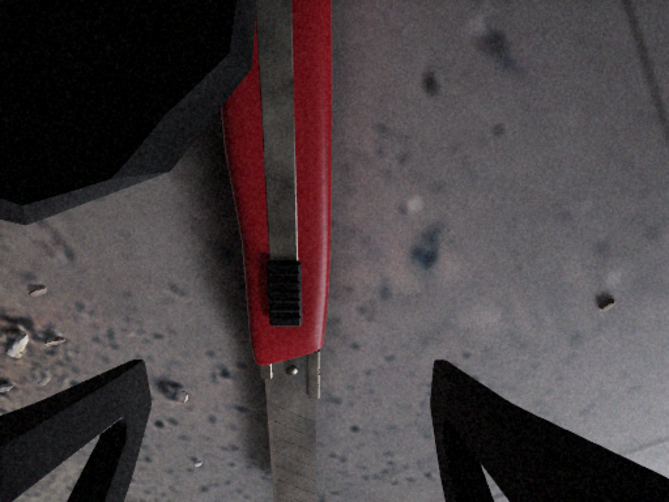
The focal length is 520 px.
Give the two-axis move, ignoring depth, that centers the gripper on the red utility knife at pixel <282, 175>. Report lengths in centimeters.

0.4 left, 4.2 up

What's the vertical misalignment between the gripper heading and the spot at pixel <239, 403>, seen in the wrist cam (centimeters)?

6.6 down

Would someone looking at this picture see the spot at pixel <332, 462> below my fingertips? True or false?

True.

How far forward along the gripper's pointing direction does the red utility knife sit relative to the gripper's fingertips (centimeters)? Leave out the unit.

3.9

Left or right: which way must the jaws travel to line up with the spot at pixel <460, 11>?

right

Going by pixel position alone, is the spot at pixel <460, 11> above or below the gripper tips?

Above.

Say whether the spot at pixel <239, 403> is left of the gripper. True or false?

True.

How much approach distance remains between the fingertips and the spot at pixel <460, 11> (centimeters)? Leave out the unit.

4.9

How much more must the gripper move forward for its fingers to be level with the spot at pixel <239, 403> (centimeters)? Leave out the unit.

7.1

